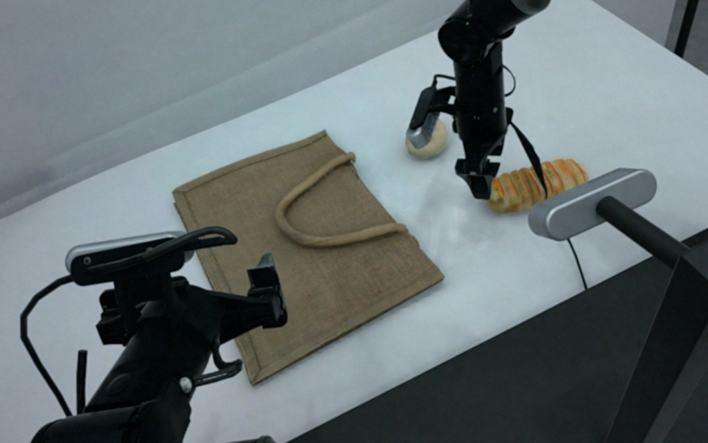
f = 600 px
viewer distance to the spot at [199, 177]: 100.5 centimeters
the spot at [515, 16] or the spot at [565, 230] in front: the spot at [565, 230]
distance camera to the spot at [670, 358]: 37.9 centimeters
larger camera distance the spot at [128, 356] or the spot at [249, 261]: the spot at [249, 261]
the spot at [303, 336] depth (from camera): 79.4 centimeters
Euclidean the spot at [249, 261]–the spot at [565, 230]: 57.8 centimeters
